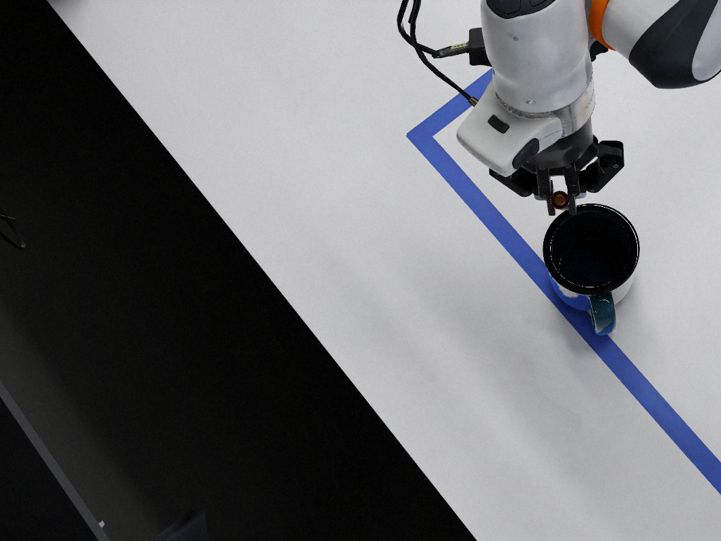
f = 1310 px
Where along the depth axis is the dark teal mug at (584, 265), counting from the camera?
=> 1.50 m.
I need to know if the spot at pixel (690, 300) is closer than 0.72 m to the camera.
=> No.
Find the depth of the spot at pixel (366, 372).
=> 1.53 m.
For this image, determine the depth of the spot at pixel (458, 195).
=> 1.57 m.
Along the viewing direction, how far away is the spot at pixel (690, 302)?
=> 1.49 m.
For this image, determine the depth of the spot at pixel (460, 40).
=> 1.63 m.
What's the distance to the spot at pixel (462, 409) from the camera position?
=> 1.50 m.
